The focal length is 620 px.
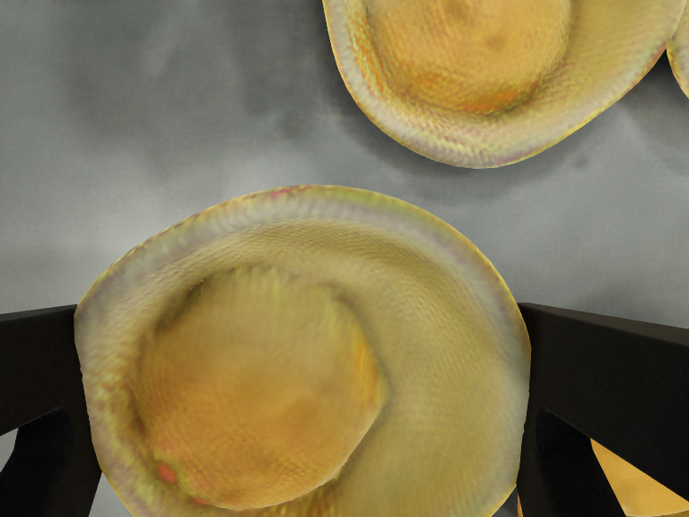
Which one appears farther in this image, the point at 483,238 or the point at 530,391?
the point at 483,238

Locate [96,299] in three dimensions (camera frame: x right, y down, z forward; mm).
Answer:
(-26, 4, 65)

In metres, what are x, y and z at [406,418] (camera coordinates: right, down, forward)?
(0.009, 0.022, 0.086)

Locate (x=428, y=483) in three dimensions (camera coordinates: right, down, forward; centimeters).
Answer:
(1.1, 2.9, 8.0)

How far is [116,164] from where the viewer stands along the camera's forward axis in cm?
12.2

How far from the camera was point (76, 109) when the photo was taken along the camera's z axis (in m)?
0.118

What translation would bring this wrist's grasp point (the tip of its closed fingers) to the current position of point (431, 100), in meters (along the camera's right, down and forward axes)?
(0.018, -0.037, 0.020)

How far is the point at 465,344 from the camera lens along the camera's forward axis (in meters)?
0.075

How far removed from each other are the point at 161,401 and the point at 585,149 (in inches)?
3.58

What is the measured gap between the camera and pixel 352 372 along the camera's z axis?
78mm

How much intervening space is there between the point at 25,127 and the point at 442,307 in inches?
3.57

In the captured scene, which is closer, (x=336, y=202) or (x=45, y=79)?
(x=336, y=202)

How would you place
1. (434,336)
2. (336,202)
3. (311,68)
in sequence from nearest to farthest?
(336,202) < (434,336) < (311,68)

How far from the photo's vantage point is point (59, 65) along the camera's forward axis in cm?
11.5

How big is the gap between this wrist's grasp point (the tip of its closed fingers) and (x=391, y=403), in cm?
1.6

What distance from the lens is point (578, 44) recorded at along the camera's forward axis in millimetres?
101

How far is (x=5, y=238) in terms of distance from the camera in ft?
0.419

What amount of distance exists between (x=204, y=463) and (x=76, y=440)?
1.5 cm

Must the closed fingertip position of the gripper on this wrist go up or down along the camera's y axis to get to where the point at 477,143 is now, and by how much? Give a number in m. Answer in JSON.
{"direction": "up", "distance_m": 0.030}

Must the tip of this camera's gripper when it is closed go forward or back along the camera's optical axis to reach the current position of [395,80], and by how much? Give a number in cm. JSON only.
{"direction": "forward", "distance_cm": 2.0}

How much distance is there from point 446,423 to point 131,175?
79 millimetres

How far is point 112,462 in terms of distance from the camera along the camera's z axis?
0.237 feet

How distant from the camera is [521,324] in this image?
0.215 feet

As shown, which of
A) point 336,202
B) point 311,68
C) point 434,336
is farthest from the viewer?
point 311,68

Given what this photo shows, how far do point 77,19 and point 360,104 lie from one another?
0.185ft

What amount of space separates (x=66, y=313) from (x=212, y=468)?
0.025 meters

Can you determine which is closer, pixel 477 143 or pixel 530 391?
pixel 530 391
